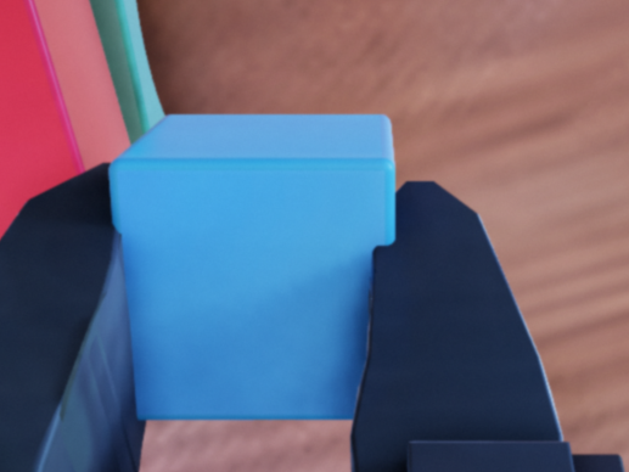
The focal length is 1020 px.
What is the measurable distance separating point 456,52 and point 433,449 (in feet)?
0.42

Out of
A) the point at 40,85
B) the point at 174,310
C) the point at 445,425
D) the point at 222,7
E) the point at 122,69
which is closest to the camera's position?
the point at 445,425

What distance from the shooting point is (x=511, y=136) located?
202 millimetres

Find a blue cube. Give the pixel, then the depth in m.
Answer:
(203, 262), 0.107 m

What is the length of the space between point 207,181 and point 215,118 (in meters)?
0.03

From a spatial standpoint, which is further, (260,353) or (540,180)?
(540,180)

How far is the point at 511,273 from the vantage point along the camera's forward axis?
21.0 centimetres

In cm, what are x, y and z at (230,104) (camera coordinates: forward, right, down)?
(20.2, -1.7, -2.6)

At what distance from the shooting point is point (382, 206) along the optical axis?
10.4 cm

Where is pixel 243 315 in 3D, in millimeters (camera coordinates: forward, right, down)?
(108, -7, 8)

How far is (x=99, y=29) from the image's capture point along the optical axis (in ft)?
0.55

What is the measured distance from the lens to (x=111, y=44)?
16.9 cm

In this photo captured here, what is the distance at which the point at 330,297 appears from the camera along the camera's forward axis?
0.352ft

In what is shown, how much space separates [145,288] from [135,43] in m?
0.08

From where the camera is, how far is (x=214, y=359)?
0.11 meters

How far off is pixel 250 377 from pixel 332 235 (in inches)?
0.72

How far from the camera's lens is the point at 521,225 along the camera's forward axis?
20.7 cm

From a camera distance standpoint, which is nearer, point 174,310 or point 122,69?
point 174,310
